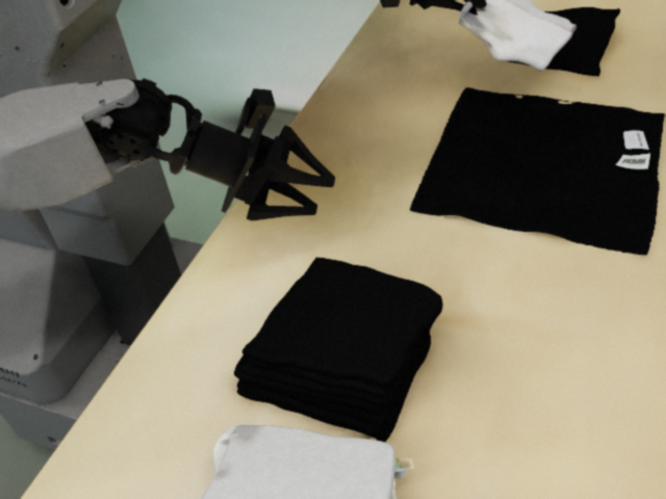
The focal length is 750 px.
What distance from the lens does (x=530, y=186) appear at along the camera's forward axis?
3.447 feet

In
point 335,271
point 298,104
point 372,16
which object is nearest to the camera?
point 335,271

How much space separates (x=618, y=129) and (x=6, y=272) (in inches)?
44.86

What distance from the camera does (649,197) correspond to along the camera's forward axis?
1013 mm

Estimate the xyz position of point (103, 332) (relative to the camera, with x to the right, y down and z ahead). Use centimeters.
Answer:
(-47.6, 17.2, 155.9)

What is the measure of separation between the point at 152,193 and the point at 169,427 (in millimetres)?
595

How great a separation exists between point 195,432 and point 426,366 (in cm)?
26.8

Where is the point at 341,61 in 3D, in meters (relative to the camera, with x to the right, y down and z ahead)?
(0.016, -0.334, 1.334)

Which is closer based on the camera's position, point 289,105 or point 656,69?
point 656,69

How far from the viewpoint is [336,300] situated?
823 mm

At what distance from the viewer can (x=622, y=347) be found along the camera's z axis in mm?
848

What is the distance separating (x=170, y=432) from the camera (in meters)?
0.827

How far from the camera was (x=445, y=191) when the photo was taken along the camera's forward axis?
1.061 metres

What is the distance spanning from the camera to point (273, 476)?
68.9 centimetres

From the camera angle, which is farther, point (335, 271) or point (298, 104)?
point (298, 104)

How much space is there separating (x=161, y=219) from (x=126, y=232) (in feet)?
0.349

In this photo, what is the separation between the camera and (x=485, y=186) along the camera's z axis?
1060mm
